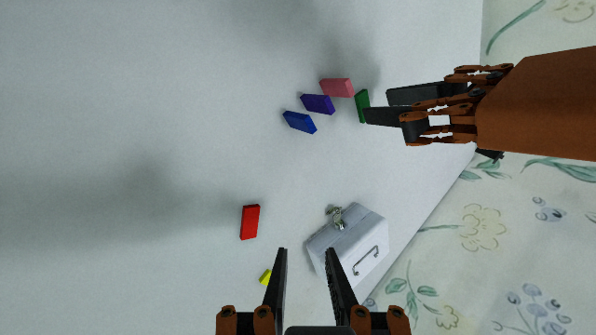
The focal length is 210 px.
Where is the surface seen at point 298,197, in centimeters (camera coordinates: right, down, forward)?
(0.1, 4.1, 28.0)

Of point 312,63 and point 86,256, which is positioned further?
point 312,63

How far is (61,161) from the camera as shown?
0.144 m

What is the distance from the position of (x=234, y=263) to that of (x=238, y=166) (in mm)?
128

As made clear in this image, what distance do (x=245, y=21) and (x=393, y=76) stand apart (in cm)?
22.7

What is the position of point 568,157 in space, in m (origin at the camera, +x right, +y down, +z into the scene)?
(0.161, -0.006, 0.123)

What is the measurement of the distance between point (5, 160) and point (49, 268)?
0.087 meters

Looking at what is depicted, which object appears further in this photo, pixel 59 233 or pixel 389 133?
pixel 389 133

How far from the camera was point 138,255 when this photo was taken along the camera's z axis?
191 mm

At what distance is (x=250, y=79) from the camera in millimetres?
196

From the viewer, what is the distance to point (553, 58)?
0.480 ft

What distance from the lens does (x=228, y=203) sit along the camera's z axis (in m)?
0.225

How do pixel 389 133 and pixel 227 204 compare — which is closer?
pixel 227 204

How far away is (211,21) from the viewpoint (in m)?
0.165

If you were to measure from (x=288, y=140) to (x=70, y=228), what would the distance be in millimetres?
199

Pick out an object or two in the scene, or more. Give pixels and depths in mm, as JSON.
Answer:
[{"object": "purple domino", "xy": [326, 107], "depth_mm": 204}, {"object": "blue domino", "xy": [300, 123], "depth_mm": 205}, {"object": "red domino", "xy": [250, 225], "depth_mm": 241}, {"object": "pink domino", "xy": [334, 85], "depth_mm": 220}]

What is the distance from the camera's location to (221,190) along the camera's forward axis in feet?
0.706

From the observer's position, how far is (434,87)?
0.216 metres
